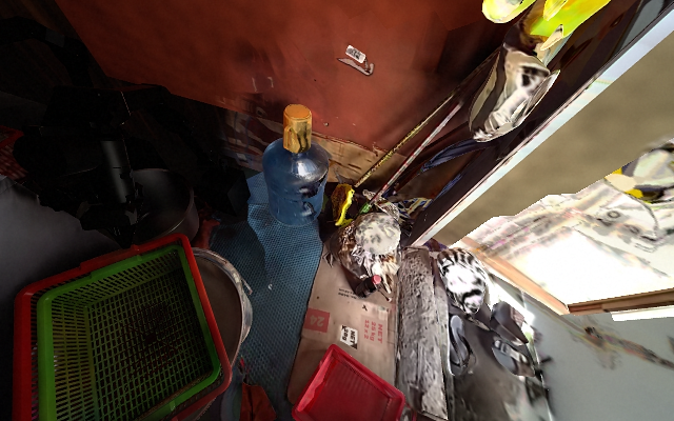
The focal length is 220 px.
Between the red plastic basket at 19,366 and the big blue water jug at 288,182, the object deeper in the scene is the big blue water jug.
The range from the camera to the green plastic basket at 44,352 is 0.36 m.
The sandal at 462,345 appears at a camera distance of 0.86 m.
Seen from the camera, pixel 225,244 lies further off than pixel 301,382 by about 0.23 m.
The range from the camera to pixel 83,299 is 0.45 m.
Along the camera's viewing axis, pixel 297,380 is 0.74 m out.
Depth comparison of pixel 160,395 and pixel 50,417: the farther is pixel 160,395.
